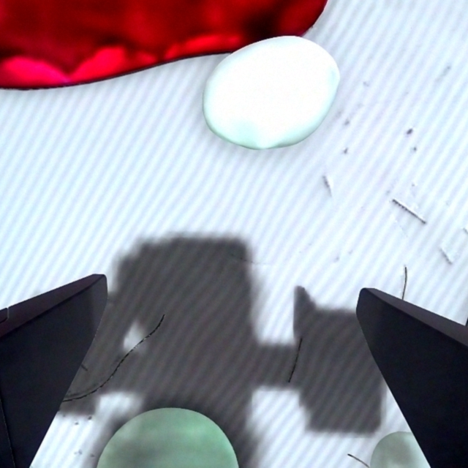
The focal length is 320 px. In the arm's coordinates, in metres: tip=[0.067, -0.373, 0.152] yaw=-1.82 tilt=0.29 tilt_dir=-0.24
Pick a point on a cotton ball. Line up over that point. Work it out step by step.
Cotton ball: pixel (268, 72)
Going straight down, the gripper lands at: (224, 267)
Error right in the picture ≈ 0.013 m
Error up in the picture ≈ 0.089 m
Picture right, in the arm's axes = (cos(yaw), sin(yaw)) = (cos(-1.82), sin(-1.82)) = (-0.247, -0.969)
Picture up, in the arm's axes = (-sin(yaw), cos(yaw)) = (0.969, -0.247)
Move = error right · picture right + error up · picture up = 0.013 · (-0.247, -0.969) + 0.089 · (0.969, -0.247) = (0.083, -0.035) m
New position = tip + move = (0.067, -0.373) + (0.083, -0.035) = (0.150, -0.408) m
Distance to move = √(0.083² + (-0.035)²) = 0.090 m
Lined up before moving (within 0.02 m)? 0.090 ≥ 0.02, so no
